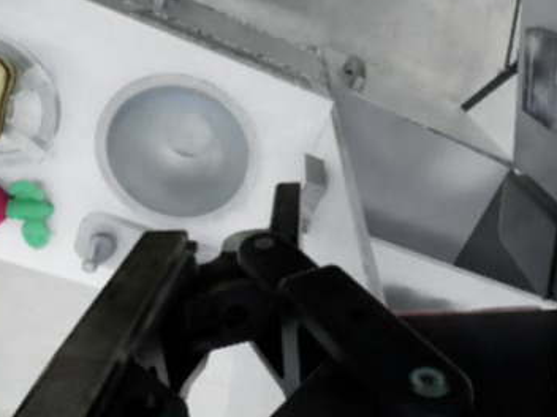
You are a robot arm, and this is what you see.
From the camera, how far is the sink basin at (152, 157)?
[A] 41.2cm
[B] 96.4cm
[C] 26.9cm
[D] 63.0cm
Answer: D
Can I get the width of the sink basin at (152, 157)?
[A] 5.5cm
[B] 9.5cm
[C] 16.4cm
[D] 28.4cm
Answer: C
